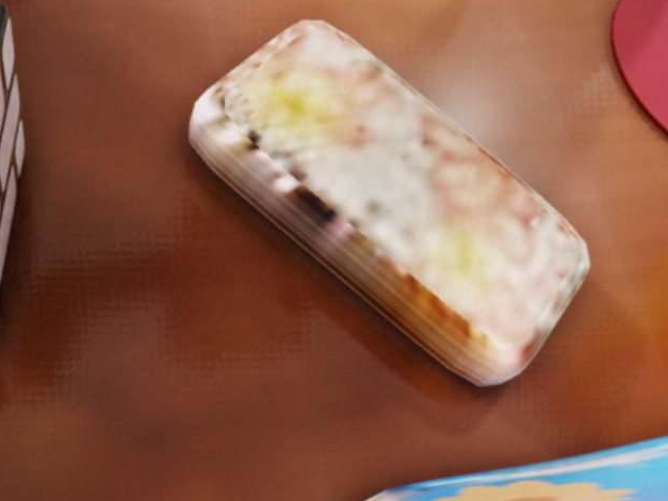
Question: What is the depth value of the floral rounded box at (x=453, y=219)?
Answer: Roughly 201 millimetres from the viewpoint.

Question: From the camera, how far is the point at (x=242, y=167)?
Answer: Its depth is about 195 millimetres.

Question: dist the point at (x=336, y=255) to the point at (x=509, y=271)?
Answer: Around 43 millimetres, point to point.

